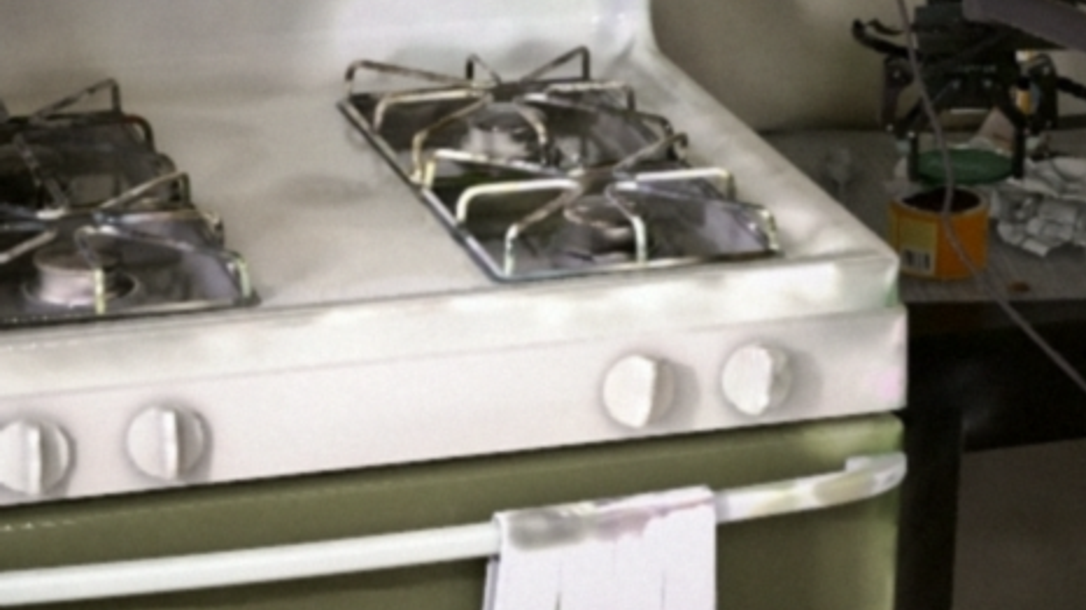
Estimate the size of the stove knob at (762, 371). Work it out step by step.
Physical span ≈ 5.2 cm
Edges: (731, 403), (783, 352)
Span in the image = √((783 - 731)² + (403 - 352)²) = 73 px
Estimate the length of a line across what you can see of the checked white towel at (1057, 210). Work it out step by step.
Physical span ≈ 8.1 cm
Edges: (1056, 244), (1059, 156)
Span in the image = √((1059 - 1056)² + (244 - 156)²) = 88 px
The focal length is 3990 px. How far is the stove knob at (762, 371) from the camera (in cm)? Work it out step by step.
Distance = focal length × physical span / span in the image = 3990 × 5.2 / 73 = 284.2 cm
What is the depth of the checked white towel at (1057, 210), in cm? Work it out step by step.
Distance = focal length × physical span / span in the image = 3990 × 8.1 / 88 = 367.3 cm
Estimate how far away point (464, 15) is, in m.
3.322
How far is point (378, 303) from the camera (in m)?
2.765
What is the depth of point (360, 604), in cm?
280.5
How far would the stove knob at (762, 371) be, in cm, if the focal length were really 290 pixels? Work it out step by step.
Distance = focal length × physical span / span in the image = 290 × 5.2 / 73 = 20.7 cm
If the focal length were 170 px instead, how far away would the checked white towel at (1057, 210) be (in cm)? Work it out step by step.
Distance = focal length × physical span / span in the image = 170 × 8.1 / 88 = 15.6 cm
